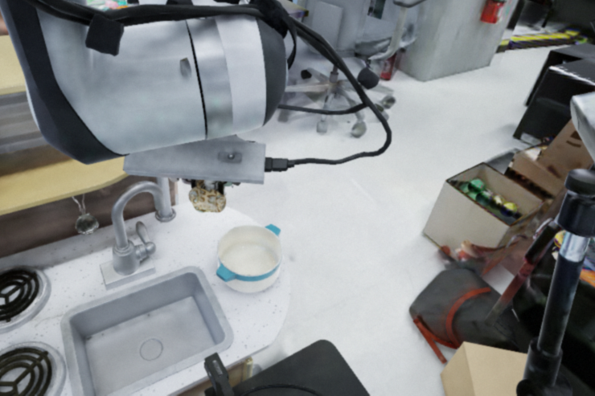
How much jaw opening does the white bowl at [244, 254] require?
11.8 centimetres
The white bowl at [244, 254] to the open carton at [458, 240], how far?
105.9 centimetres
